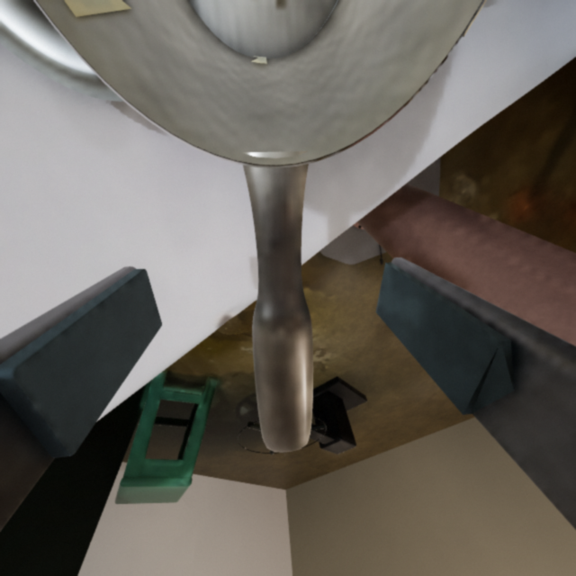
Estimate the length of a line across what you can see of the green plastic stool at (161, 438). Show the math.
Physical span: about 29.6 cm
Opposite edges: (135, 431), (198, 449)
Span in the image = sqrt((198 - 135)^2 + (449 - 431)^2) = 66 px
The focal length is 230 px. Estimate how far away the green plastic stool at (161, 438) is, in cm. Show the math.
Distance = focal length * physical span / span in the image = 230 * 29.6 / 66 = 103.2 cm
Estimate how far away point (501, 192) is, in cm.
88.2
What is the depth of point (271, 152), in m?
0.05
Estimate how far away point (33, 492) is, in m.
0.77
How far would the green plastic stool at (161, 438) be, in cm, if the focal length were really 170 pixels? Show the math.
Distance = focal length * physical span / span in the image = 170 * 29.6 / 66 = 76.2 cm
